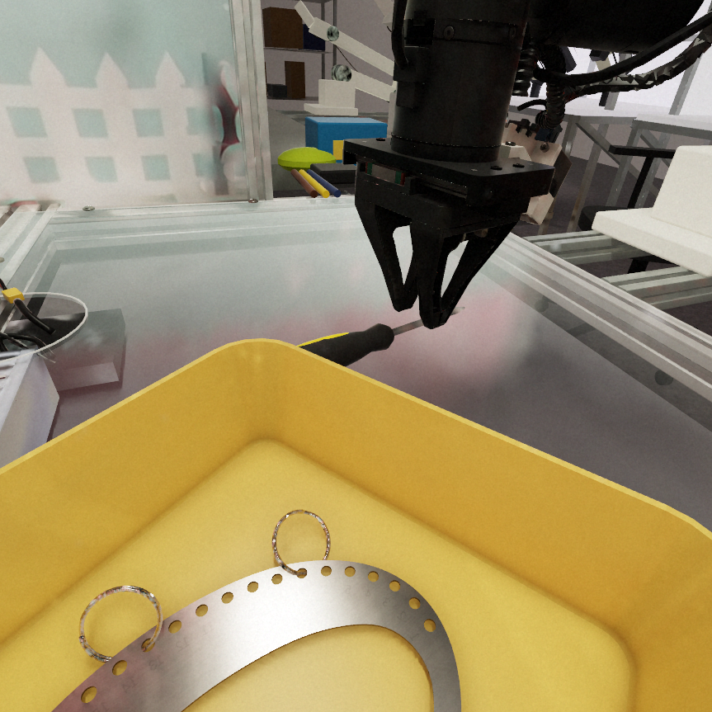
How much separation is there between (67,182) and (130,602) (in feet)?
1.758

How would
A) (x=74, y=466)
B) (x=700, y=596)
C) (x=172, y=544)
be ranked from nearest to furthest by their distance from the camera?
(x=700, y=596), (x=74, y=466), (x=172, y=544)

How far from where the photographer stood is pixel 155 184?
0.549 metres

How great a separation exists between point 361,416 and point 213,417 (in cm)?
6.4

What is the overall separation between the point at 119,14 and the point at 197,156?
0.488 feet

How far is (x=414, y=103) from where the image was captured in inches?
7.82

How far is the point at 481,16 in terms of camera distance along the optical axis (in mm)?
176

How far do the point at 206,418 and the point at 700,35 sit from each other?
0.346m

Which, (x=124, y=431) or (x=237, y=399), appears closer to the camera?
(x=124, y=431)

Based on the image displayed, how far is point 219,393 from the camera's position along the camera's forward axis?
0.617ft

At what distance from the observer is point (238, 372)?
193 mm

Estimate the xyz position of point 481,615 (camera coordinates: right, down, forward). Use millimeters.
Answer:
(43, 88, 149)

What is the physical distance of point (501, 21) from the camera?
178 mm

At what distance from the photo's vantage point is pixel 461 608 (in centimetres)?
15.0

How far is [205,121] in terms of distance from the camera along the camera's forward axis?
1.739 ft

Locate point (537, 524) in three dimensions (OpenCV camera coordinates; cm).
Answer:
(6.2, 5.8, 14.8)

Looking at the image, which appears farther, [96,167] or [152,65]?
[96,167]

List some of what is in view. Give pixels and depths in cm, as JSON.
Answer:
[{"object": "keyring", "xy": [207, 652], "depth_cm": 13.5}]
